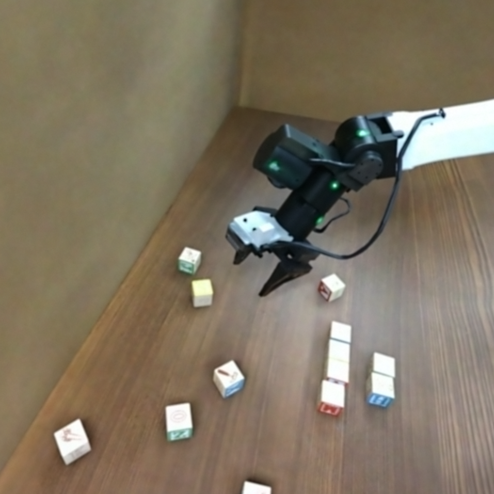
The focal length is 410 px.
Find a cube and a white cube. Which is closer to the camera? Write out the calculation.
Cube: at (198, 294), depth: about 65.9 cm
White cube: at (329, 391), depth: about 55.6 cm
Compare the depths: 55.6 < 65.9
Answer: white cube
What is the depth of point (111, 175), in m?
0.575
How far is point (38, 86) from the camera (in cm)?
38.8
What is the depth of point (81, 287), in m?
0.567
